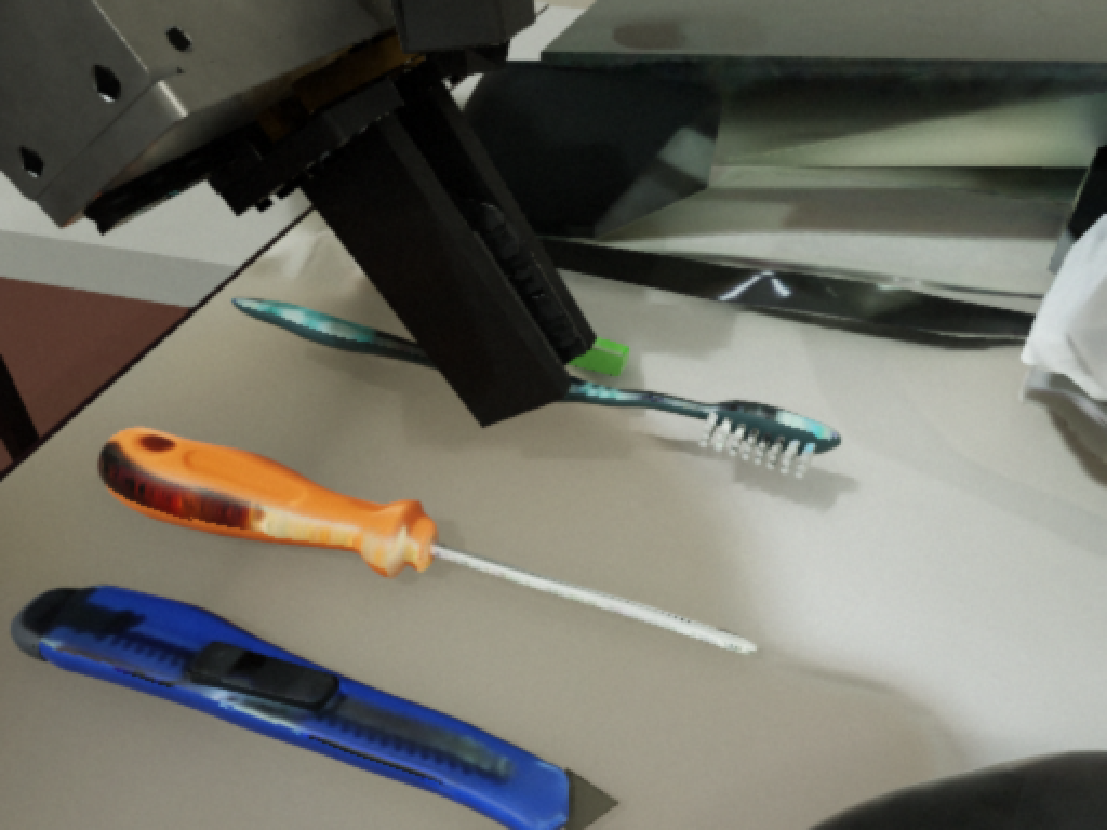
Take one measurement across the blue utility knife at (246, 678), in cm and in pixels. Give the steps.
True size: about 13.4 cm
Edges: (30, 601), (609, 809)
Size in the image = sqrt((609 - 30)^2 + (809 - 601)^2) = 615 px
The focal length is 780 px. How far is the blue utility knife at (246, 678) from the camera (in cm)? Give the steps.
Distance = focal length * true size / size in the image = 780 * 13.4 / 615 = 17.0 cm
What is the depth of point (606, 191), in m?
0.357
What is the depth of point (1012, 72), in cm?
34.0
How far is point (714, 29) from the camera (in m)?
0.389
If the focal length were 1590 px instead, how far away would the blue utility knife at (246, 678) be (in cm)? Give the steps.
Distance = focal length * true size / size in the image = 1590 * 13.4 / 615 = 34.6 cm
